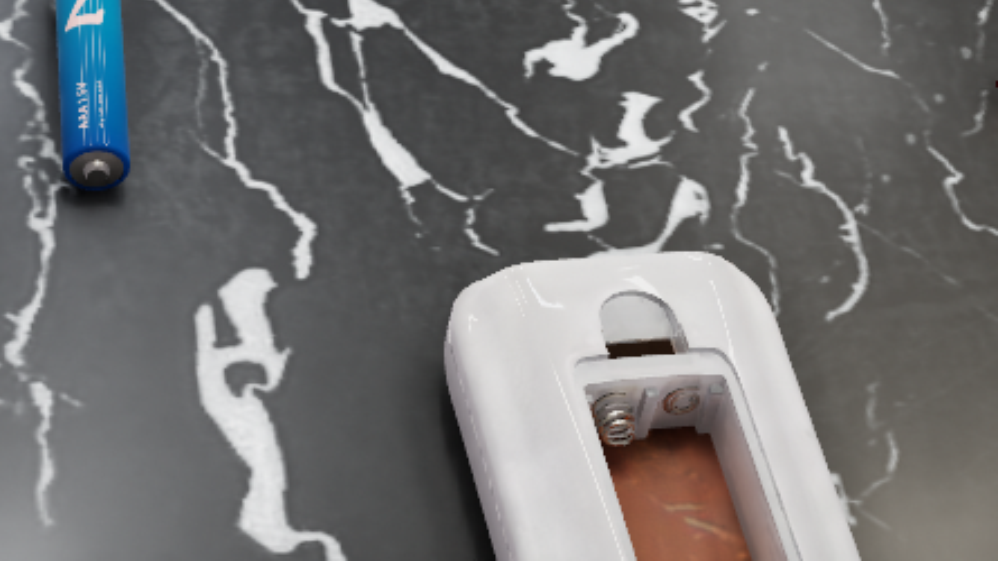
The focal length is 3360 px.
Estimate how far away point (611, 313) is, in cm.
48.8
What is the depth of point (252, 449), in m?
0.487
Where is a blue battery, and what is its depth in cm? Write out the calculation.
Location: (97, 95)
Endpoints: (58, 72), (125, 69)
Apparent size = √((125 - 58)² + (72 - 69)²) = 67 px
Actual size ≈ 1.0 cm
Depth = focal length · actual size / apparent size = 3360 · 1.0 / 67 = 50.1 cm
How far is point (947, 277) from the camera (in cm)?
53.2
